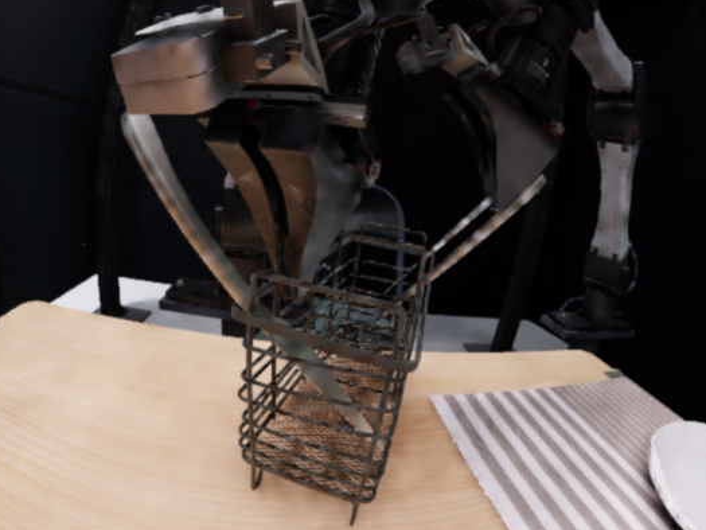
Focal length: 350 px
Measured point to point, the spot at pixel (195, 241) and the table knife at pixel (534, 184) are 7.7 in apart.
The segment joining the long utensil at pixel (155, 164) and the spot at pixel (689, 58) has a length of 70.7 in.
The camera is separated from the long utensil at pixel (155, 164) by 4.9 in.
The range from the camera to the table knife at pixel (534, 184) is 7.7 in.
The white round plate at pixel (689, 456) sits 7.1 in from the camera.
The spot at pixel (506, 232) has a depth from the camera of 63.7 in.
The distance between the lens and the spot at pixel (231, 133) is 5.1 in.
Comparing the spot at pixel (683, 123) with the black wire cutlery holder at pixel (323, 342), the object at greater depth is the spot at pixel (683, 123).
